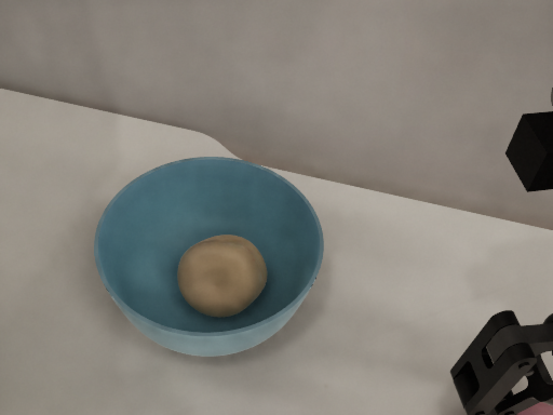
Compute the norm of the vector from the point at (379, 19) to the point at (391, 170). I need it in mm.
151mm
Compute the norm of the vector from the point at (174, 196) to the point at (367, 162). I need it in mm.
186mm
Compute the norm of the vector from the point at (104, 300) to the point at (248, 310). I need it in mm.
107mm
I wonder if the point at (248, 310) is further away from the camera than the point at (391, 170).
No
Give me the depth of the point at (174, 196). I need it in mm.
522mm
